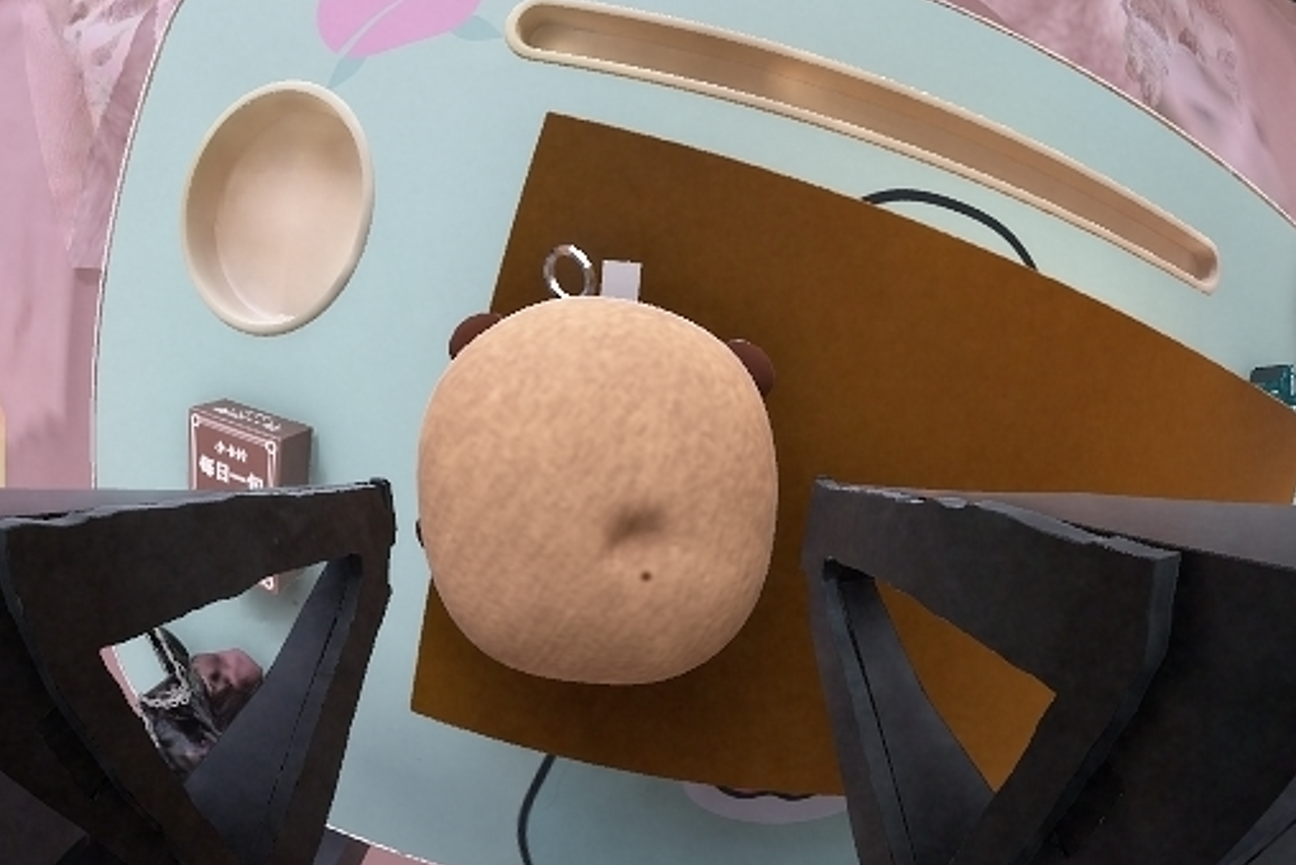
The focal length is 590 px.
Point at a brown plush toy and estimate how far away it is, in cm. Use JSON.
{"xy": [575, 514], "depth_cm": 6.7}
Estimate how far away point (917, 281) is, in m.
0.099
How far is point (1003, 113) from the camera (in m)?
0.163
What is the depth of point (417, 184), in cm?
16.8
